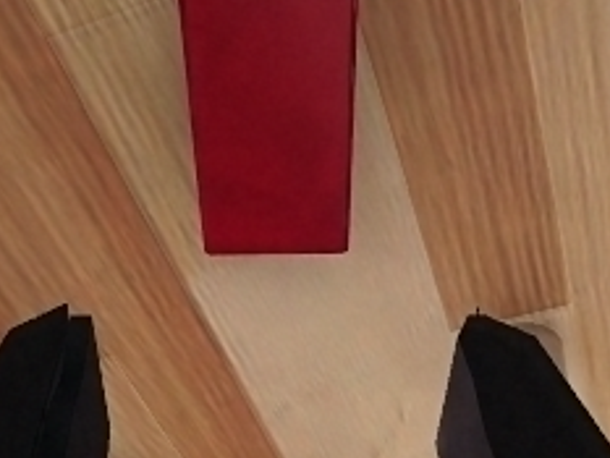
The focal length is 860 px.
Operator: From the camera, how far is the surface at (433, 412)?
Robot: 251 millimeters.
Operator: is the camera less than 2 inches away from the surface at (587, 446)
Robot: No.
